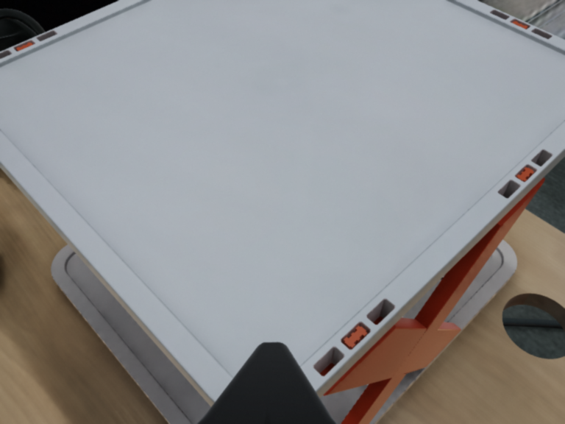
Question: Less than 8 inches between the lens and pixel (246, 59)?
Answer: nope

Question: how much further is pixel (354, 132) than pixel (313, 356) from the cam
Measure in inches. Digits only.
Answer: 2.8

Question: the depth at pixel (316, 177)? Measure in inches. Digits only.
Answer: 9.1

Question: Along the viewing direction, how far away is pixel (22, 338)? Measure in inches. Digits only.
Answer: 14.6

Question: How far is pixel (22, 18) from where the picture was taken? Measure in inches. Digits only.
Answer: 20.1

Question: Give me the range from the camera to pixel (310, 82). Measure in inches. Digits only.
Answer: 10.7

